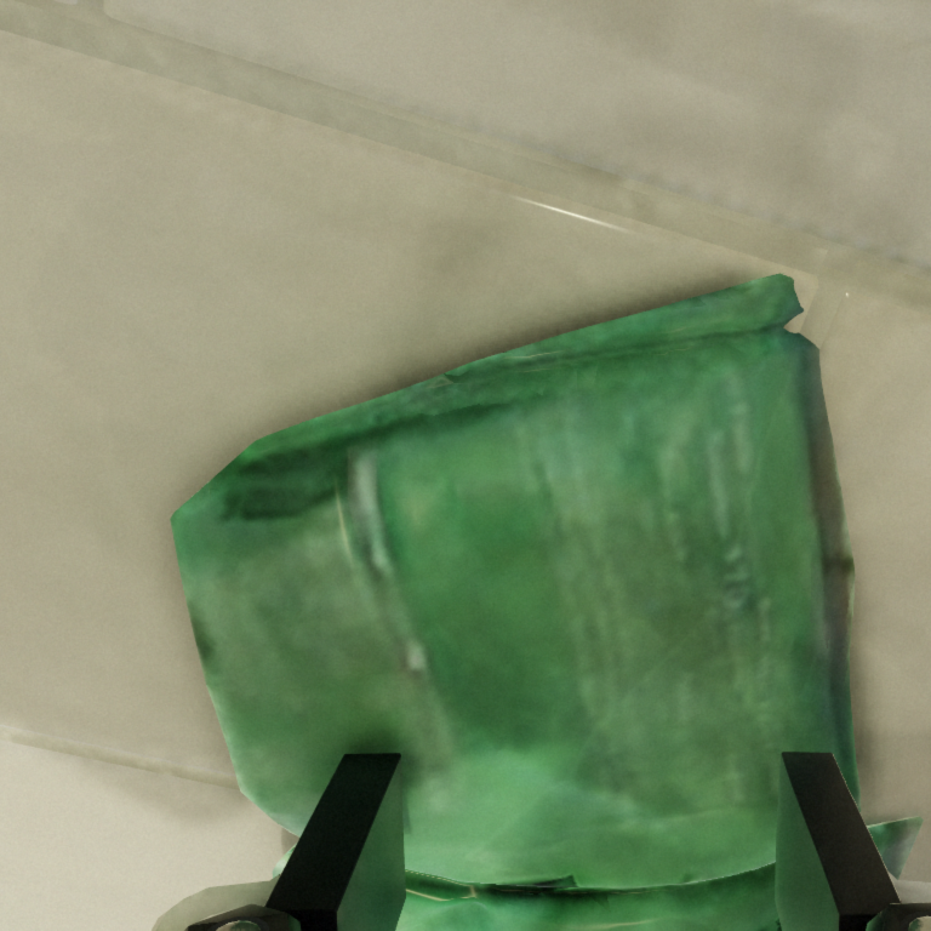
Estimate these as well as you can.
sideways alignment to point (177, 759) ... left by 2.5 in
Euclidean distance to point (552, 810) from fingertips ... 0.5 in
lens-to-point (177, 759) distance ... 7.1 in
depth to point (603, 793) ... 6.5 in
